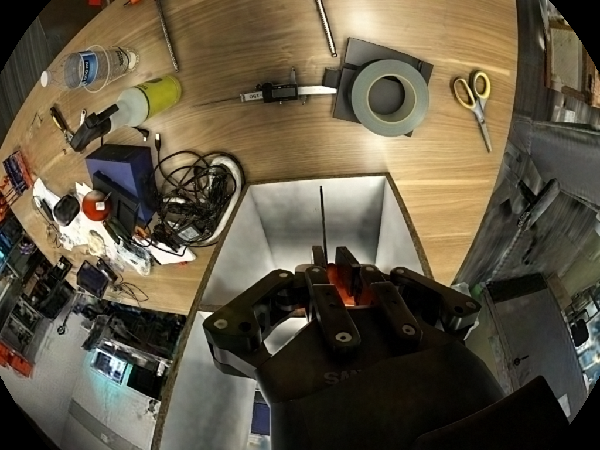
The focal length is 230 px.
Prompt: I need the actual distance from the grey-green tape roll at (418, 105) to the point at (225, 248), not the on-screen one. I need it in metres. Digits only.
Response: 0.385

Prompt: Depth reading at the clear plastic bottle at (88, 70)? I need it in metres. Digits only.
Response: 0.197

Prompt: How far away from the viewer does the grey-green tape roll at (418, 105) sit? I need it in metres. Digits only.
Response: 0.295

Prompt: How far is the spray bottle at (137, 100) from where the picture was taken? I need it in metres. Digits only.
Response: 0.256

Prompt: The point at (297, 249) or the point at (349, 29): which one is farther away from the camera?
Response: point at (297, 249)

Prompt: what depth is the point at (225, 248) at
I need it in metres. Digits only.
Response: 0.363

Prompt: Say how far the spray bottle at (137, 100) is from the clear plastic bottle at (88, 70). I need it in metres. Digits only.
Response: 0.123

